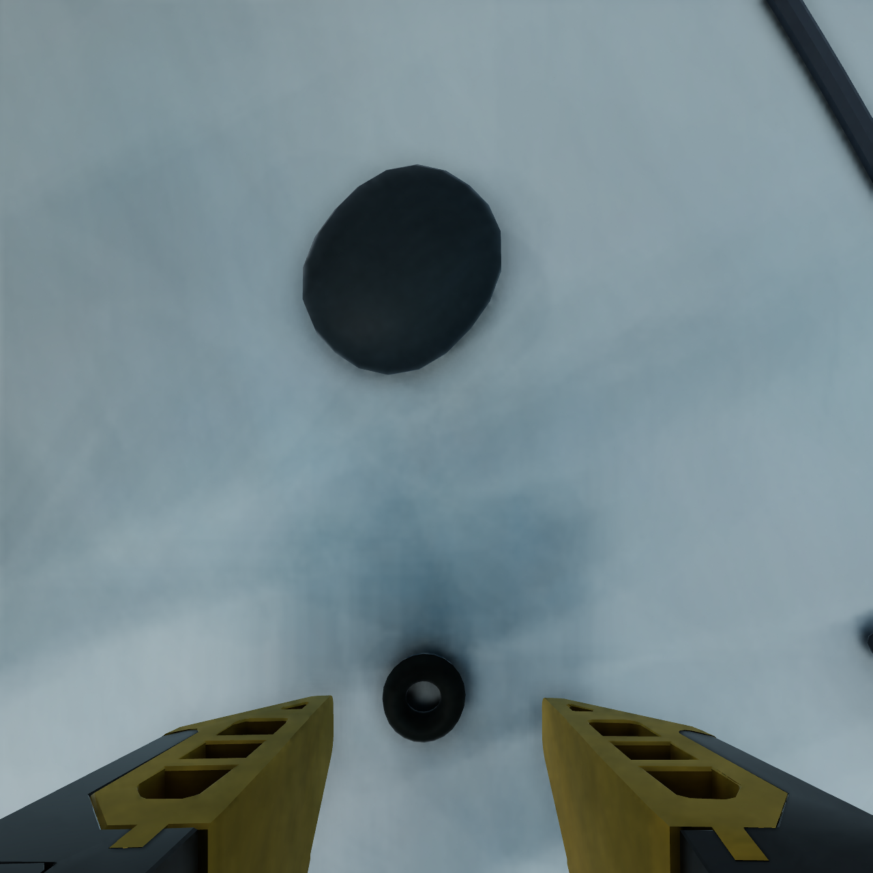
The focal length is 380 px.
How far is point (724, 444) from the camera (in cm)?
12.1
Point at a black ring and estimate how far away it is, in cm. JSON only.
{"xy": [451, 690], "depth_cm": 11.1}
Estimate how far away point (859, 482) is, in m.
0.120
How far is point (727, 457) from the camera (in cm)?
12.1
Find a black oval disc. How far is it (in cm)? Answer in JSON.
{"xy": [385, 288], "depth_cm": 9.4}
